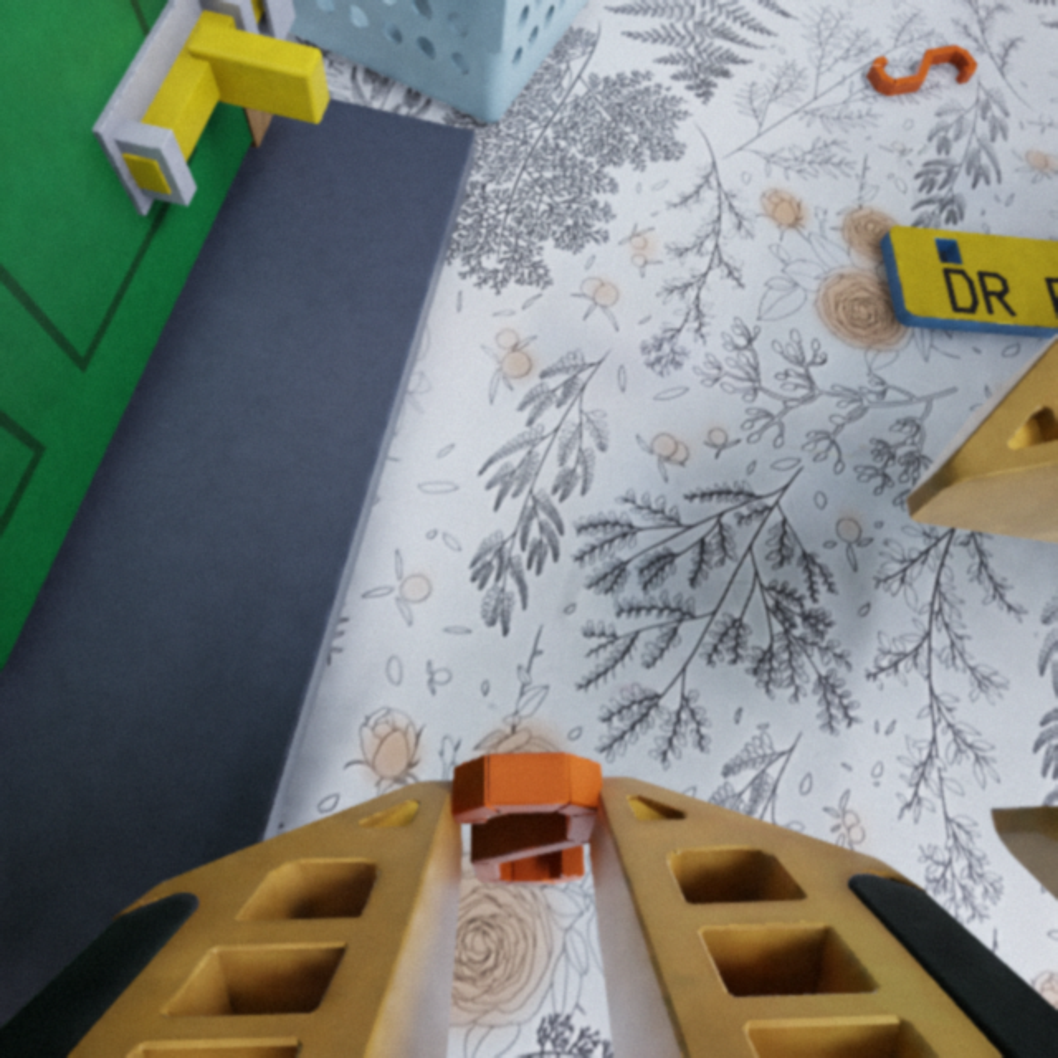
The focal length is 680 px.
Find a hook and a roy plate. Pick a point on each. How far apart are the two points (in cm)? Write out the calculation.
Hook: at (561, 791), depth ≈ 7.9 cm
Roy plate: at (979, 301), depth ≈ 26.8 cm
Difference in the image plane ≈ 21.1 cm
Depth difference = 26.8 − 7.9 = 18.9 cm
Total distance = √(difference in the image plane² + depth difference²) = √(21.1² + 18.9²) = 28.3 cm
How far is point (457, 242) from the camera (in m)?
0.261
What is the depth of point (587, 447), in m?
0.236
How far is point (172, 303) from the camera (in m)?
0.211
